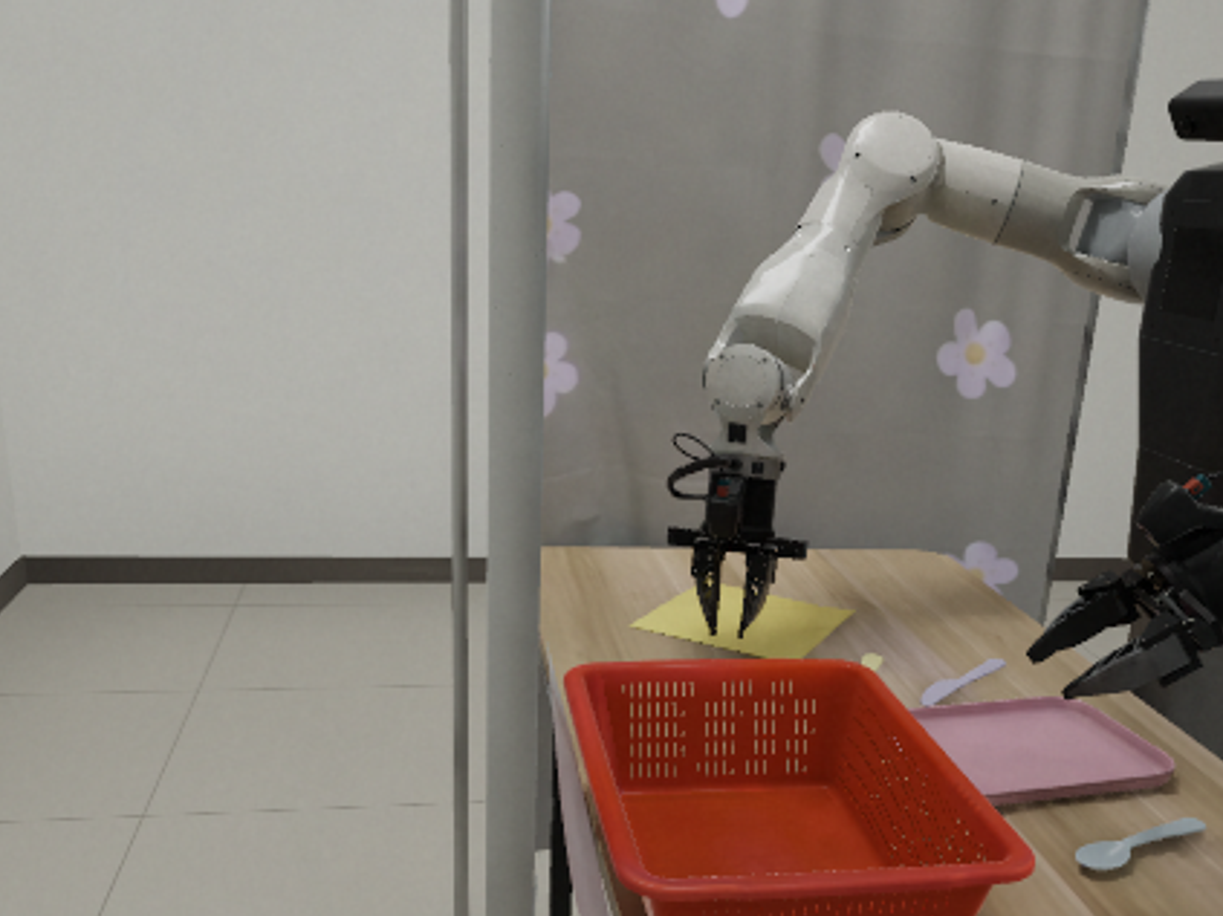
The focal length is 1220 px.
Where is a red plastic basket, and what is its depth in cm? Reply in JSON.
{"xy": [810, 859], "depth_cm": 91.9}
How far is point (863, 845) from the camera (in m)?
0.945
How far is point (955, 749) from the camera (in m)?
1.117
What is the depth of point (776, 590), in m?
1.528
